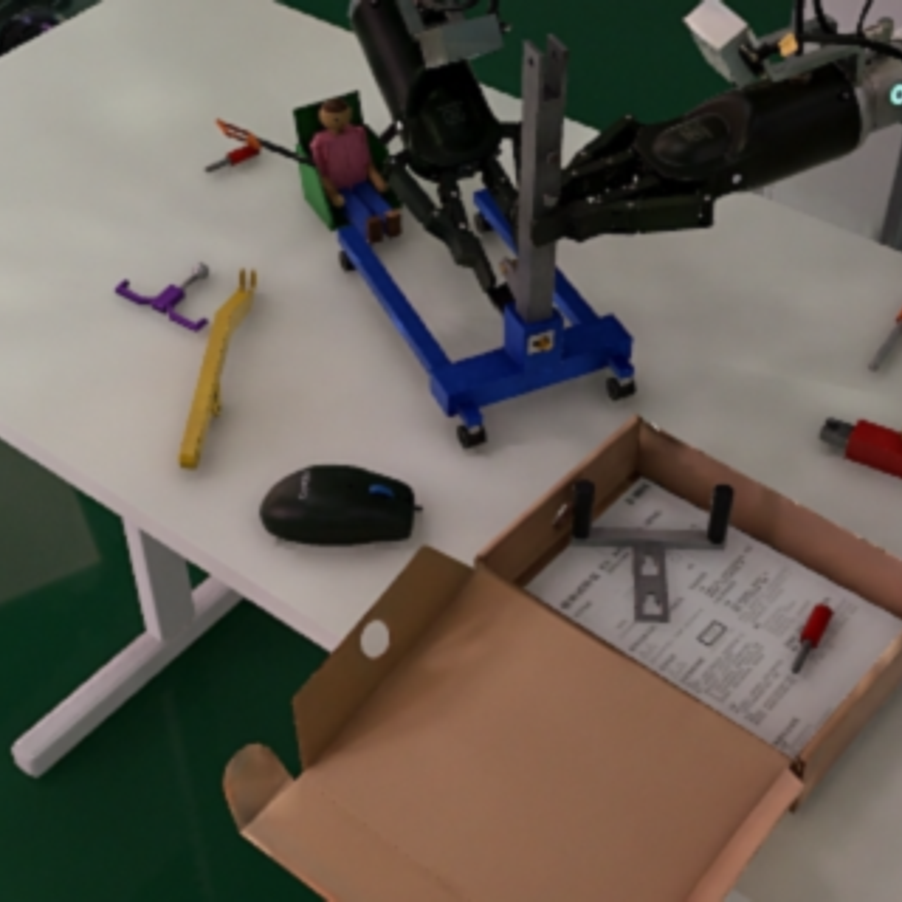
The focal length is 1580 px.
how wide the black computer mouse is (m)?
0.06m.
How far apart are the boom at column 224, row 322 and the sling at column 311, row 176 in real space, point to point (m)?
0.21m.
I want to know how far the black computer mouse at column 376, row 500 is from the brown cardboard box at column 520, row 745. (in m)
0.22m.
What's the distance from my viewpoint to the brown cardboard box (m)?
0.93m.
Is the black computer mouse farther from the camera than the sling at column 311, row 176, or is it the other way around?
The sling.
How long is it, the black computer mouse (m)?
0.11m.
